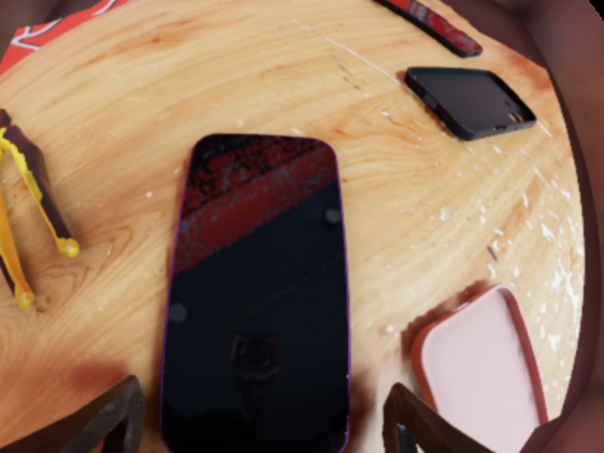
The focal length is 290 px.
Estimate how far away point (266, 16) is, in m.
0.196
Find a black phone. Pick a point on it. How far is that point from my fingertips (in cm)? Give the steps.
Where the fingertips would meet: pixel (262, 402), depth: about 9.5 cm
Black phone: pixel (262, 322), depth: about 10.4 cm
Forward = object depth - fingertip depth = 10.4 - 9.5 = 0.9 cm
Right of the fingertips: about 0.0 cm
Down from the fingertips: about -2.8 cm
Straight-line distance = sqrt(forward^2 + right^2 + down^2) = sqrt(0.9^2 + 0.0^2 + (-2.8)^2) = 2.9 cm
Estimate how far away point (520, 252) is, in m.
0.130
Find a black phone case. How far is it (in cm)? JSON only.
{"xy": [444, 90], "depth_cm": 16.9}
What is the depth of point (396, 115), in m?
0.157
